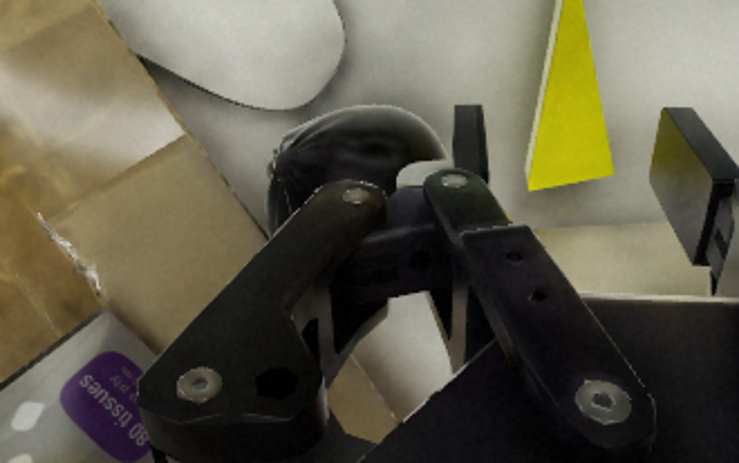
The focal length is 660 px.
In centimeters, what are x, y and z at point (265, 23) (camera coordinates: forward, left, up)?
(21.0, 3.3, 6.9)

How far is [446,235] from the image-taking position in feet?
0.36

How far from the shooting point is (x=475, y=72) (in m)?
0.21

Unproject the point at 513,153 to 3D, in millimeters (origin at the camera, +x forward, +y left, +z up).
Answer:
(213, -48, 27)

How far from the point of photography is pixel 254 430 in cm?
8.2

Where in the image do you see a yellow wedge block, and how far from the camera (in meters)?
(578,119), 0.177 meters

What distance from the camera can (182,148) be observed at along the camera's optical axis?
0.646ft

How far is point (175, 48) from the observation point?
0.22m

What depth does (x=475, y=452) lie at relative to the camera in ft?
0.26

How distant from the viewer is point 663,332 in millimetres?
92

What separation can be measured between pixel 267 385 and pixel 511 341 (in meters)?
0.03

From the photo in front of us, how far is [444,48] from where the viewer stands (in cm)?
20.6

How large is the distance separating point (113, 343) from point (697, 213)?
149mm
